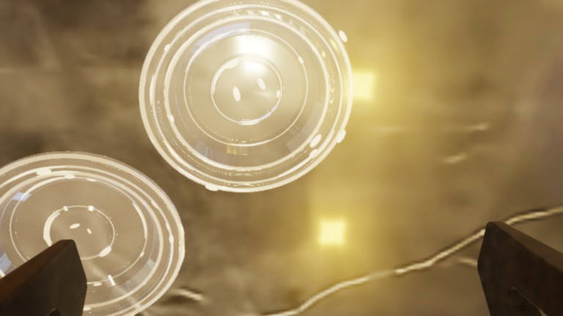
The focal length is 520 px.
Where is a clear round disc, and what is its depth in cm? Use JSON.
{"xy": [264, 85], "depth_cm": 21.6}
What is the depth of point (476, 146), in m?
0.25
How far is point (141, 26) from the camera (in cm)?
20.0
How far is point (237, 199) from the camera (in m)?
0.24
